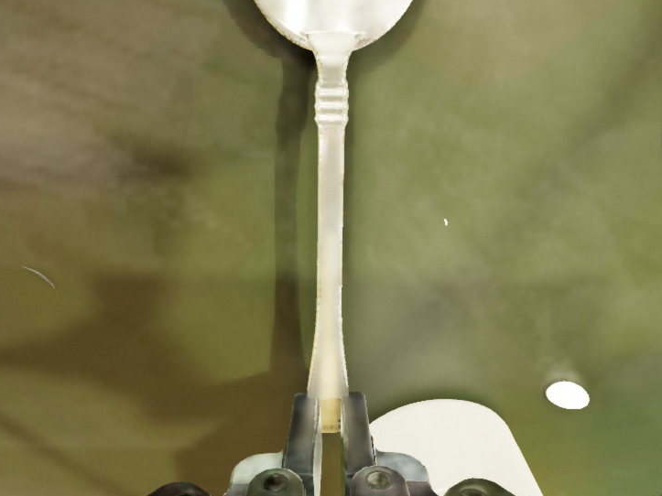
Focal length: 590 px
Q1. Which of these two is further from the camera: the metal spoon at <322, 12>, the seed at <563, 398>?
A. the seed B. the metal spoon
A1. A

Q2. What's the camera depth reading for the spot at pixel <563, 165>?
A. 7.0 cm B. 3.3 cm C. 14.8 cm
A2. C

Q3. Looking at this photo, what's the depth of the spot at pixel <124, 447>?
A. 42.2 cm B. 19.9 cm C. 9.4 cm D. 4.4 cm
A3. B

